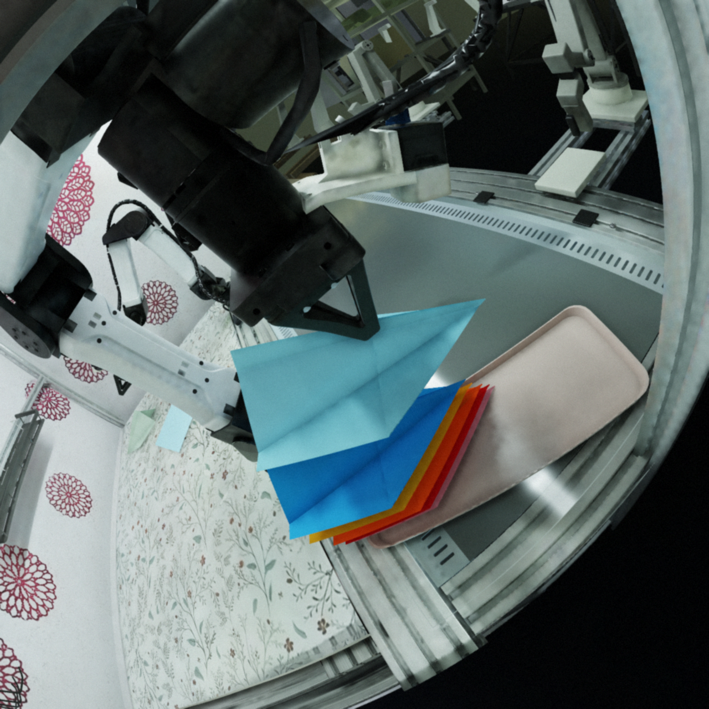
Prompt: What's the camera depth reading for the point at (202, 613), in inches? No need to be exact. Number only.
Response: 16

Prompt: What is the distance between the camera and the mint paper plane at (138, 425), in inches? No need to be exact. Number only.
Response: 38

Prompt: Camera distance of the light blue paper plane at (340, 397), in inches? No need to be exact. Number only.
Response: 10

Prompt: The point at (255, 412) closer than 5 in to the lens?
Response: no

Prompt: How far off is the point at (343, 165) from whoever took this picture, in inches? No need to be exact. Number only.
Response: 7

